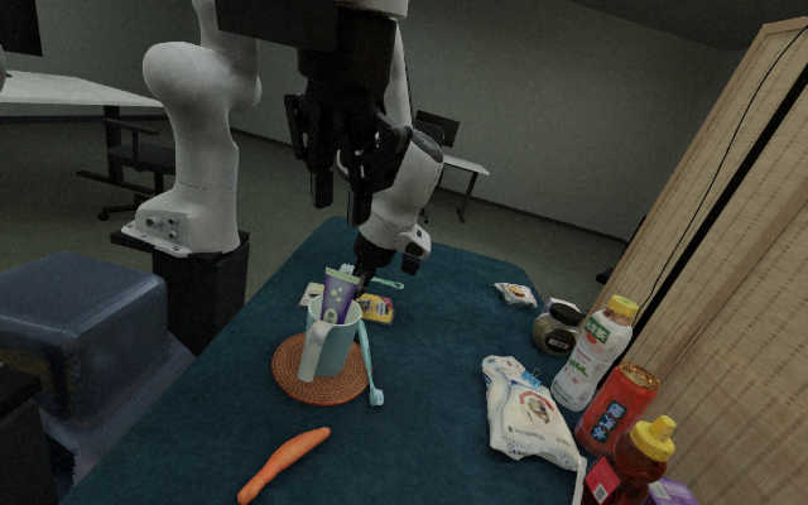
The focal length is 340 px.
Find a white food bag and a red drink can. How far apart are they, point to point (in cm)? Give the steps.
White food bag: at (520, 424), depth ≈ 47.6 cm
Red drink can: at (617, 407), depth ≈ 47.8 cm
Offset across the image ≈ 14.1 cm
Depth offset = 47.8 - 47.6 = 0.2 cm
Total distance = √(offset across the image² + depth offset²) = √(14.1² + 0.2²) = 14.1 cm
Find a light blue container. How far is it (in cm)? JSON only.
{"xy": [326, 362], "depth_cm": 49.2}
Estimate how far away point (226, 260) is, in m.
0.740
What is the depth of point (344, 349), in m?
0.492
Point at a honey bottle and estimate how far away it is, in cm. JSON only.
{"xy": [634, 476], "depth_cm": 39.0}
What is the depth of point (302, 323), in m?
0.614
